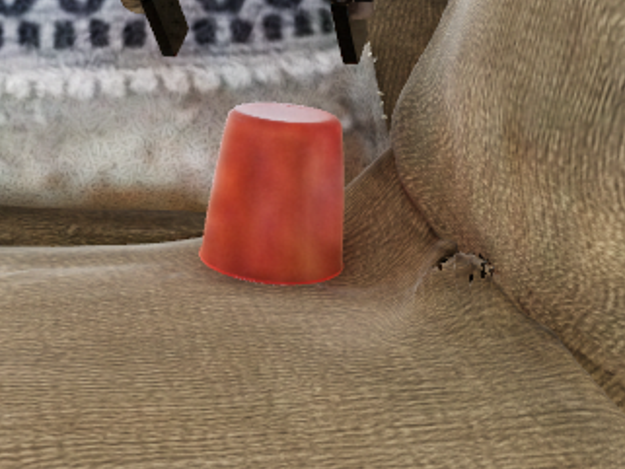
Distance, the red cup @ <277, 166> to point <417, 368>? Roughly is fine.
14 centimetres

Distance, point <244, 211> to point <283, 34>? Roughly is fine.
18 centimetres

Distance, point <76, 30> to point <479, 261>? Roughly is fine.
29 centimetres

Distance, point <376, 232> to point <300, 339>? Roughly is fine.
14 centimetres

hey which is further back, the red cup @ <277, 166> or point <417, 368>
The red cup @ <277, 166>

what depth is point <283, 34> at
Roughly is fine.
66 centimetres

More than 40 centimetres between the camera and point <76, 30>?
Yes

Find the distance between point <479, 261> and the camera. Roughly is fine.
53 centimetres

